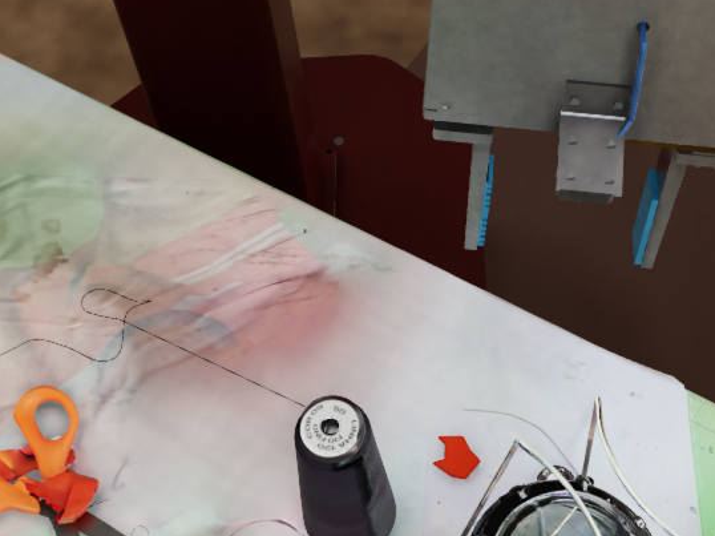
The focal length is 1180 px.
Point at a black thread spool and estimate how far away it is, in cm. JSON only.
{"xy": [358, 506], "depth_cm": 58.9}
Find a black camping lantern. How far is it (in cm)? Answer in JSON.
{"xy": [529, 524], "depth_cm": 49.5}
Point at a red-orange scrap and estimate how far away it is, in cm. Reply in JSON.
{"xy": [453, 464], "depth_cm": 66.1}
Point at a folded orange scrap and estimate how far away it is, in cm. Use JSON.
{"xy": [12, 460], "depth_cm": 68.6}
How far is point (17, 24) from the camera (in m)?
2.102
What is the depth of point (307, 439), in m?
0.560
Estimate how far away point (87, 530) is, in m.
0.655
